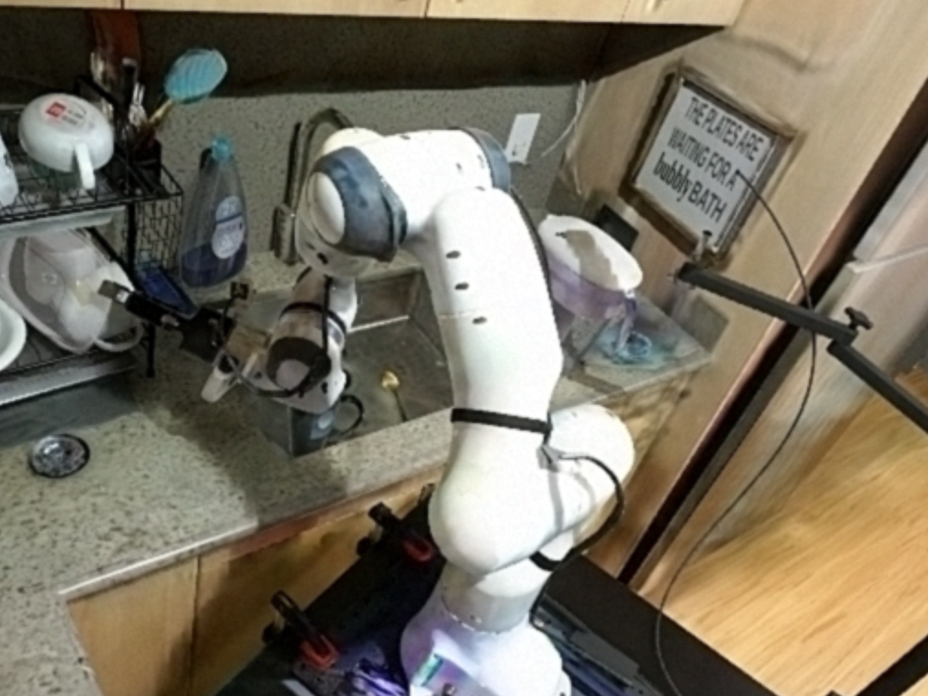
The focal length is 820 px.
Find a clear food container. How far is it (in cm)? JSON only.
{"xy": [32, 275], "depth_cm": 114.6}
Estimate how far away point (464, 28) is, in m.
1.54
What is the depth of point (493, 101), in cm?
170.9
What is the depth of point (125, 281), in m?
1.18
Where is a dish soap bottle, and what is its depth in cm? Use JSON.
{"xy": [213, 213], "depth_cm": 137.6}
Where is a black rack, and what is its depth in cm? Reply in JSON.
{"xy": [129, 174], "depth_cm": 111.6}
